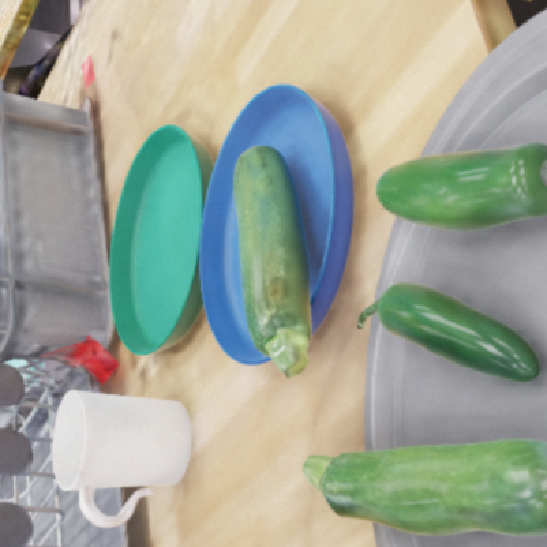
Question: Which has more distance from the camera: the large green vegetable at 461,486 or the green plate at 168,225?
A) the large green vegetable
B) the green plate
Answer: B)

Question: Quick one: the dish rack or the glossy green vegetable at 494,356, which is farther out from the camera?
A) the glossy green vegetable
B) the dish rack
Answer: B)

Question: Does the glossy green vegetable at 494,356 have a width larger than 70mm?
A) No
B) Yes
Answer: A)

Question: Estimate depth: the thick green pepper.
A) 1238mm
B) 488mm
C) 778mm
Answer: B)

